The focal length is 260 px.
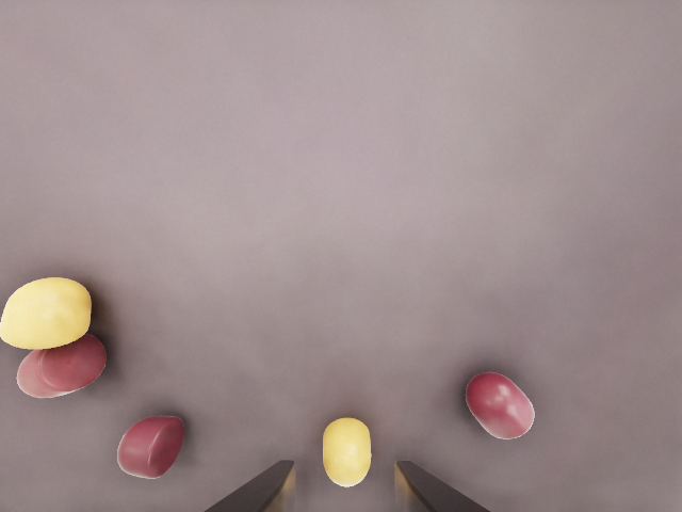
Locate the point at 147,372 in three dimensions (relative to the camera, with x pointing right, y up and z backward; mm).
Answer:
(-51, -31, -69)

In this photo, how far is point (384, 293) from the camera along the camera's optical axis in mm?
63

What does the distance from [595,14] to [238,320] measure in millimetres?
95

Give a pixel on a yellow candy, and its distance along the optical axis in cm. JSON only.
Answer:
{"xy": [348, 451], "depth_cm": 6.4}

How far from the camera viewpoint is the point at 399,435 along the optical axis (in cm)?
7.5

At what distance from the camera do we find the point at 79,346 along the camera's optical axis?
0.199 feet

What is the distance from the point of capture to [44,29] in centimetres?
4.8

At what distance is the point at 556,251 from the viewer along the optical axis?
6.0cm

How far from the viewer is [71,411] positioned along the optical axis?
72 mm

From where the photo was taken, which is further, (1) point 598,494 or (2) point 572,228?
(1) point 598,494

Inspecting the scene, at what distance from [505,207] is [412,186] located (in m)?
0.021

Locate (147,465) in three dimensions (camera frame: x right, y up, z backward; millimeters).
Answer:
(-45, -49, -61)

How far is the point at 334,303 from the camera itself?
6.3cm

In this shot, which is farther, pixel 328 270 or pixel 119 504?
pixel 119 504

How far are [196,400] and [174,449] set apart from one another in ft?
0.041

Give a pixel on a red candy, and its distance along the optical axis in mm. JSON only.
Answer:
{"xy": [62, 361], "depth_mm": 57}

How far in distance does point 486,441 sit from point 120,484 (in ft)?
0.364

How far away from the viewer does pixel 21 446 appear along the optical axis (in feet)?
0.247
